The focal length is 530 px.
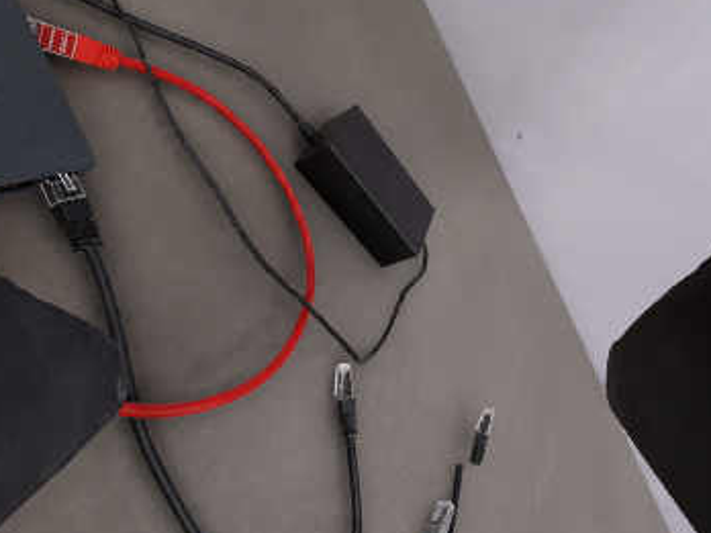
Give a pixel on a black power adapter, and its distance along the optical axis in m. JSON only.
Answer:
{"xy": [385, 229], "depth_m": 0.385}

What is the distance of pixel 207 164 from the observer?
1.050 ft

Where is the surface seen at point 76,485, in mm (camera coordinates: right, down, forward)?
(-110, 87, 232)

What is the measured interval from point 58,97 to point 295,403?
19.7 cm

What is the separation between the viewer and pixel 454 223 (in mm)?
527

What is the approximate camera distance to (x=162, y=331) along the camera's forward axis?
0.900 ft

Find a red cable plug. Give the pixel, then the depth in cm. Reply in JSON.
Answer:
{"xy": [78, 47], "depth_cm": 26.5}

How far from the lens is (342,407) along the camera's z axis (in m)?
0.334

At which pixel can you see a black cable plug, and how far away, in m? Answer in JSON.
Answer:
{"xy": [66, 186], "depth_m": 0.236}

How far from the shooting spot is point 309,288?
0.322 meters

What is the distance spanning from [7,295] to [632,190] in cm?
64.6

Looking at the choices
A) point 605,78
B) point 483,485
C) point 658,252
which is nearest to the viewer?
point 483,485

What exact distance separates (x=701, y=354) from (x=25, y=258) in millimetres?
252

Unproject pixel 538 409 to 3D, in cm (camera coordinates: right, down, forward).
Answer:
(19.6, 15.2, 55.7)

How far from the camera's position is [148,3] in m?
0.318

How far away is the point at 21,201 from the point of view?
24.3cm

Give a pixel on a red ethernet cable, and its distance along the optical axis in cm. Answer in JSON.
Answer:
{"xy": [172, 409], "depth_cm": 24.2}

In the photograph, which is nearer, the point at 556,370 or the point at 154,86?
the point at 154,86

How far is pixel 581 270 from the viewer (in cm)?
67.1

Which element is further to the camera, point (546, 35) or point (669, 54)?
point (546, 35)

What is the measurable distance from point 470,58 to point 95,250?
1.698 feet
